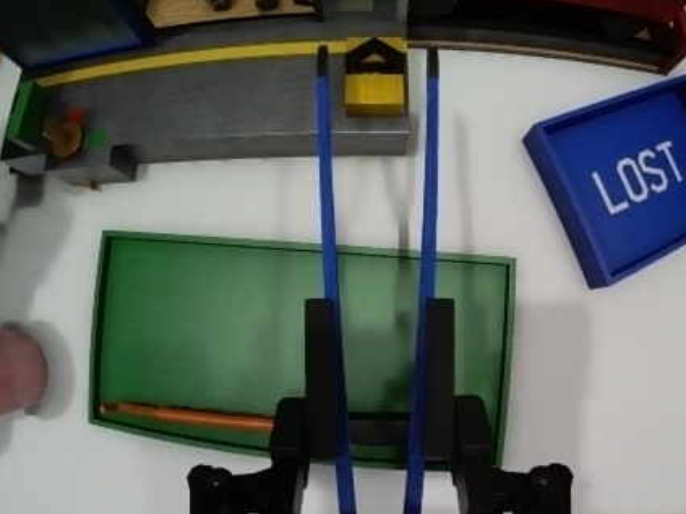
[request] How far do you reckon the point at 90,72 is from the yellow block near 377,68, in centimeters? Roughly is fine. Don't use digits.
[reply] Nineteen centimetres
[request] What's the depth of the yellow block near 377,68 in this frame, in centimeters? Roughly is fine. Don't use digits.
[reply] Twenty-three centimetres
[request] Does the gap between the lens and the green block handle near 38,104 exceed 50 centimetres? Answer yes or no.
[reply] No
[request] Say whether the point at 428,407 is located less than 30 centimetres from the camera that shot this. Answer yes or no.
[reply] Yes
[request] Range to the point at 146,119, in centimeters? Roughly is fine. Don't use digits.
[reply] Twenty-five centimetres
